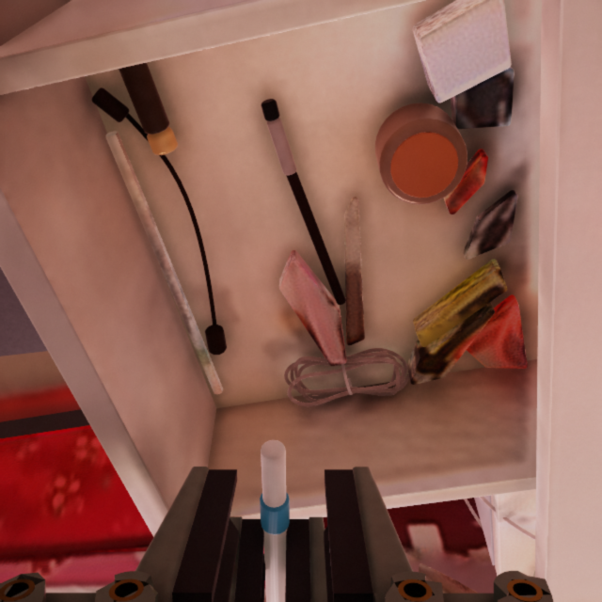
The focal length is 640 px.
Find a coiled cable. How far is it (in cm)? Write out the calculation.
Pixel: (400, 383)
Edge pixels: (288, 384), (407, 368)
Size in pixels = sqrt((407 - 288)^2 + (384 - 368)^2) = 120 px
True size ≈ 7.7 cm
Distance = focal length * true size / size in pixels = 640 * 7.7 / 120 = 41.1 cm
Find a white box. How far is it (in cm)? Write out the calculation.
Pixel: (475, 26)
Edge pixels: (446, 5), (485, 80)
Size in pixels = sqrt((485 - 446)^2 + (80 - 5)^2) = 85 px
True size ≈ 3.8 cm
Distance = focal length * true size / size in pixels = 640 * 3.8 / 85 = 28.6 cm
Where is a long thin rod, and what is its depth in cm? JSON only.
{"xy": [113, 143], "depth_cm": 32.3}
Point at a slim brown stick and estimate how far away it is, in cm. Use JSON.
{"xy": [358, 335], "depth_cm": 40.0}
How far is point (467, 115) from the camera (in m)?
0.308
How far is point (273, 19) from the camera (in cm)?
21.0
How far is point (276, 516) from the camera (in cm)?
19.8
